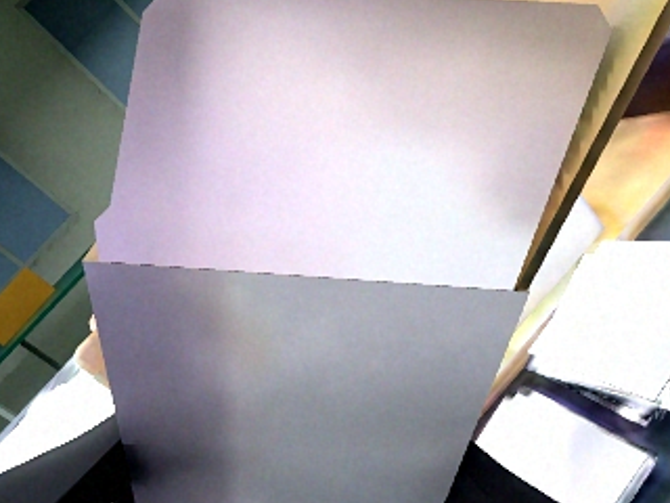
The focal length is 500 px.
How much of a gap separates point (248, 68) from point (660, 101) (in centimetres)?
41.4

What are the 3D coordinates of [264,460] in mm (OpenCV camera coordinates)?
(-11, 33, 77)

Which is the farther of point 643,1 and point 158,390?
point 158,390

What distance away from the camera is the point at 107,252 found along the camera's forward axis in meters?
0.056

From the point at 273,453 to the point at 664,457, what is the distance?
23.4 cm

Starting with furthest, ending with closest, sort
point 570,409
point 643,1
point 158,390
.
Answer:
point 570,409 > point 158,390 > point 643,1

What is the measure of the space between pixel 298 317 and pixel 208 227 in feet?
0.053

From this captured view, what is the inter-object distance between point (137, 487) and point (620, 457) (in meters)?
0.232

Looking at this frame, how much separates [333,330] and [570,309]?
0.919 ft

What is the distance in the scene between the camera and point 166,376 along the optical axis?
0.067m

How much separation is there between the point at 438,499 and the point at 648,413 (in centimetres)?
20.6

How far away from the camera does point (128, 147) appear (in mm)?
51

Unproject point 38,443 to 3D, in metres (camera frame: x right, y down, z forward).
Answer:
(-0.497, 0.320, 0.781)

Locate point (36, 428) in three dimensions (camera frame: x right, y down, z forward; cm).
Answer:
(-54.6, 32.3, 85.2)

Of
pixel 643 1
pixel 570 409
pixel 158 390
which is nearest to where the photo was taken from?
pixel 643 1

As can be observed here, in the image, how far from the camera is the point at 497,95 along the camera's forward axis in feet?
0.167

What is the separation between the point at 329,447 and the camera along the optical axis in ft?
0.249

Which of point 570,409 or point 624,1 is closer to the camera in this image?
point 624,1

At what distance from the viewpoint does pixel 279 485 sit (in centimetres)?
8.1

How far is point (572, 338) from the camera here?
0.291m

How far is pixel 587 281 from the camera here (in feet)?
1.024

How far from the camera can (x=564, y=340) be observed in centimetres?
29.3

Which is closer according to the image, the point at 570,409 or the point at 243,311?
the point at 243,311
